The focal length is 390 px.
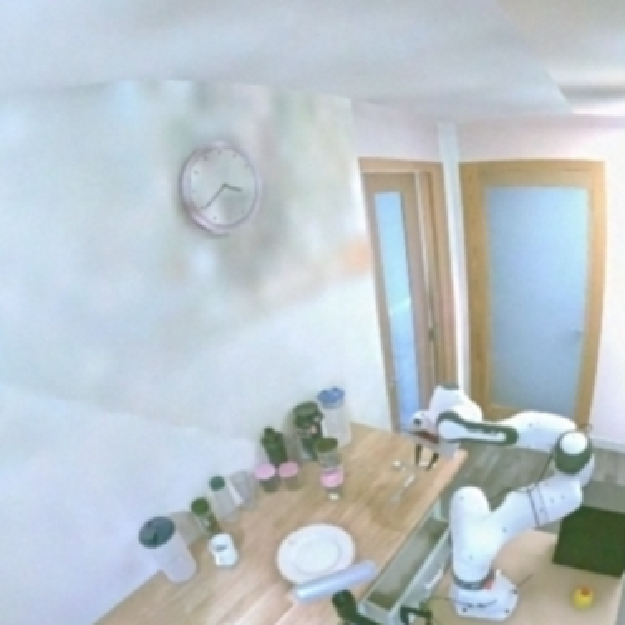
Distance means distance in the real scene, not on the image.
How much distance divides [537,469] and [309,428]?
1891 mm

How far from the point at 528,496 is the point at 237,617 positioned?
0.892 metres

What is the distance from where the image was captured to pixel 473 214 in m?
2.539

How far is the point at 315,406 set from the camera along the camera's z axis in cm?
154.6

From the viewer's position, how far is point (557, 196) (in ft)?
6.913

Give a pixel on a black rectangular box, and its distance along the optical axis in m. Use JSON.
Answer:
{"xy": [620, 508], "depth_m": 0.724}

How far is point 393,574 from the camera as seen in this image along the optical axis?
1.108 meters

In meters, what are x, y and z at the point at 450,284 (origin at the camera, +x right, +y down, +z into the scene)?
(0.966, -0.219, 2.650)

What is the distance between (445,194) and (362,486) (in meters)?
2.014

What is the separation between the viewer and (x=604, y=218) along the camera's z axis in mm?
1905

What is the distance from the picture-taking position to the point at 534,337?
97.70 inches

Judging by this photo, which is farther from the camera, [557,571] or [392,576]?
[392,576]

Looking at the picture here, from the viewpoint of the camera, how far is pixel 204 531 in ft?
3.948

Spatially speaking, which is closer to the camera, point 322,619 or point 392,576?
point 322,619

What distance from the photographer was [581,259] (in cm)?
210.7

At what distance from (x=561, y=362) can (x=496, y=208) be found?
3.967 feet

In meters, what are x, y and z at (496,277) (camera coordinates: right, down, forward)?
(1.301, -0.286, 2.576)

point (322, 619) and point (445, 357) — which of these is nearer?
point (322, 619)
